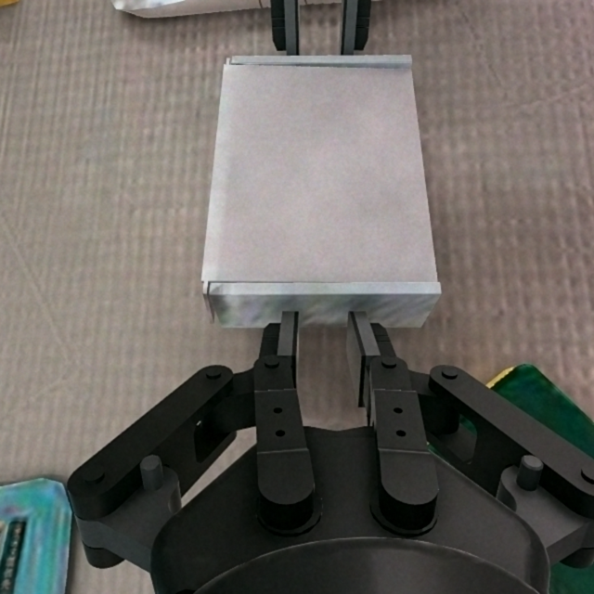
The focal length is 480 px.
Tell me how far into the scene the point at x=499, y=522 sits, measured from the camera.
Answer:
10.4 centimetres
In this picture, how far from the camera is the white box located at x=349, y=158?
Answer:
21.8 centimetres
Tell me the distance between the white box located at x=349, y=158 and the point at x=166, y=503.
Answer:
16.2 centimetres
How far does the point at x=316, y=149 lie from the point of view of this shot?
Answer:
22.0 centimetres
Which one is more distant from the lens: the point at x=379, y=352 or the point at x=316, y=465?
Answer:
The point at x=379, y=352
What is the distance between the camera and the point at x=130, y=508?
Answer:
11.5 centimetres
